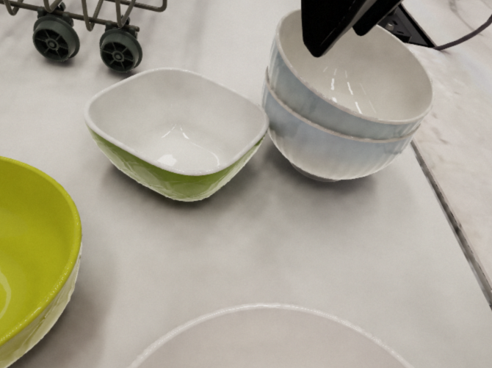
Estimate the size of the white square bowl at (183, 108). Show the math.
Real span: about 10.4 cm
Edge pixels: (99, 91), (243, 165)
Apparent span = sqrt((243 - 99)^2 + (165 - 91)^2) = 162 px
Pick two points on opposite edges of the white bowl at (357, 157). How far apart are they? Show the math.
Real span: about 9.4 cm
Edge pixels: (265, 113), (393, 161)
Apparent span = sqrt((393 - 265)^2 + (161 - 113)^2) = 137 px
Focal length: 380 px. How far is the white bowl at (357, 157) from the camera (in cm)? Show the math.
Distance = focal length * real span / apparent span = 380 * 9.4 / 137 = 26.1 cm
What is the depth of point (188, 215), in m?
0.251
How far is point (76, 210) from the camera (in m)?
0.170
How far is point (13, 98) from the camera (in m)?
0.290
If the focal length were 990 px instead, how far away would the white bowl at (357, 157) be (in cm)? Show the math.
Distance = focal length * real span / apparent span = 990 * 9.4 / 137 = 67.9 cm
